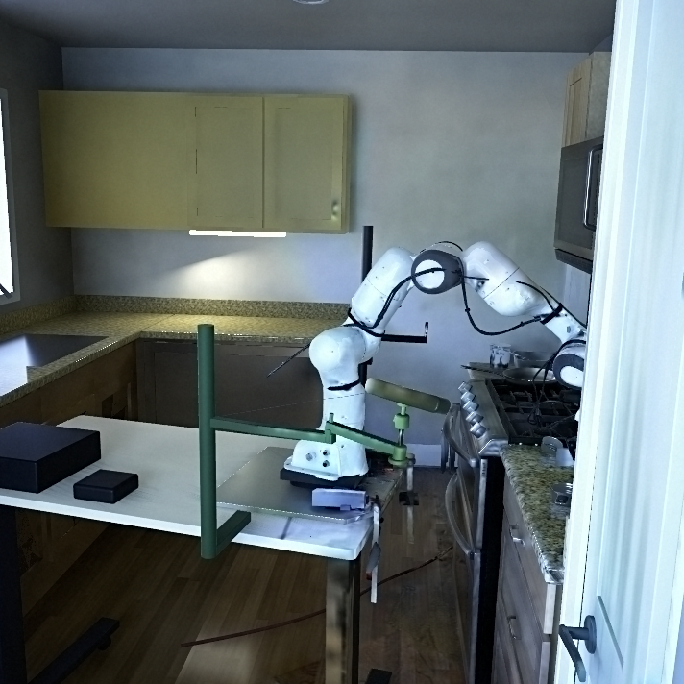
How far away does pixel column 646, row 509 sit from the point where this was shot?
0.96 metres
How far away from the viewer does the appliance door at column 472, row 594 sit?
2.31 metres
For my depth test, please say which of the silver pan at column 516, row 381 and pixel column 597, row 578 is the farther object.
the silver pan at column 516, row 381
